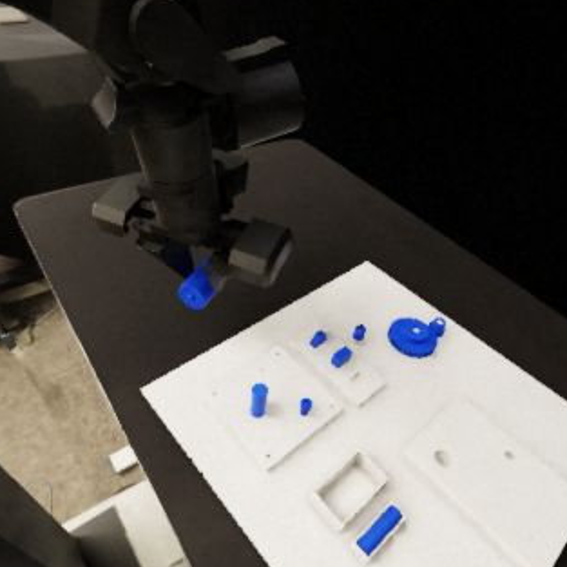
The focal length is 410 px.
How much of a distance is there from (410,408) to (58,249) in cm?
53.1

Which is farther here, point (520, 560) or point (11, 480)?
point (11, 480)

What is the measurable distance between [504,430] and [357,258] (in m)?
0.322

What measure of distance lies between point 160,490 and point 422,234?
0.577 metres

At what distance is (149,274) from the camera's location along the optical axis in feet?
1.905

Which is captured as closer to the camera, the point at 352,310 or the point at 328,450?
the point at 328,450

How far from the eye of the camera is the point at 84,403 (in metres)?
1.329

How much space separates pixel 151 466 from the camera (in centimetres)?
37.8

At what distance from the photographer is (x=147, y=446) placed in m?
0.393

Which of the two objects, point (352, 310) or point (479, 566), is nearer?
point (479, 566)

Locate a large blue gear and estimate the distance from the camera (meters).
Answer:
(413, 341), 0.503 meters

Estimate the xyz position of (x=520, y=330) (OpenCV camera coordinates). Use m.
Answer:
(0.335, 0.071, 0.566)

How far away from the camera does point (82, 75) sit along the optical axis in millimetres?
1410

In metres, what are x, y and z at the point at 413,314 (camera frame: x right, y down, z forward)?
(0.182, 0.047, 0.561)

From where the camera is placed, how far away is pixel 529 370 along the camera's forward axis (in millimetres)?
513

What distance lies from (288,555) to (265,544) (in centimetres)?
2.2

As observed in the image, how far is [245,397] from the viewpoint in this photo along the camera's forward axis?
429mm

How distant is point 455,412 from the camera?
0.433m
